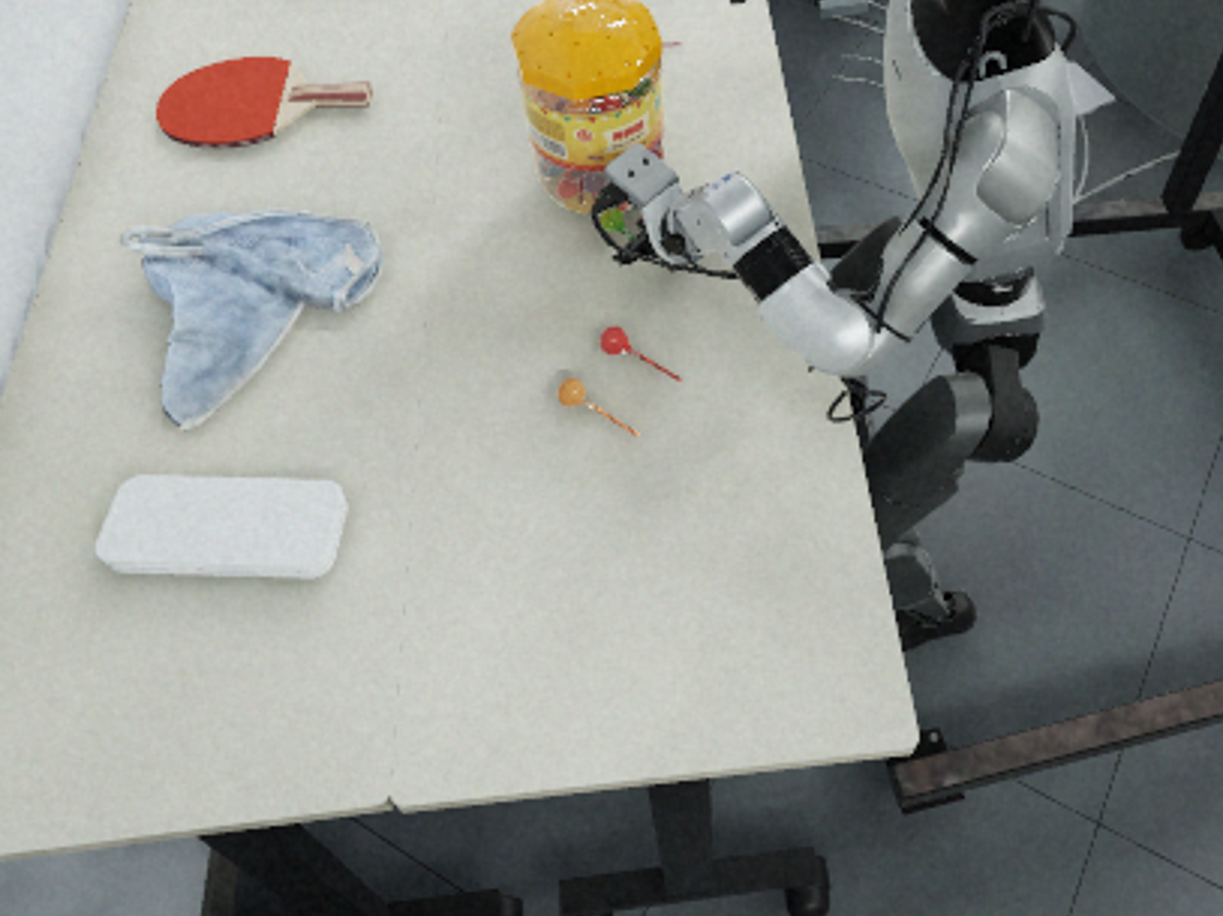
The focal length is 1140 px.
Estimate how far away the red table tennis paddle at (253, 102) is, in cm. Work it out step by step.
Actual span ≈ 25.3 cm
Edge pixels: (157, 102), (368, 102)
Span in pixels = 368 - 157 = 211 px
Depth = focal length · actual span / span in pixels = 1140 · 25.3 / 211 = 136.7 cm
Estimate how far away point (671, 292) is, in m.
1.18
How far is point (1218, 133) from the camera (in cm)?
198.9
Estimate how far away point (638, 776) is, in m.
0.87
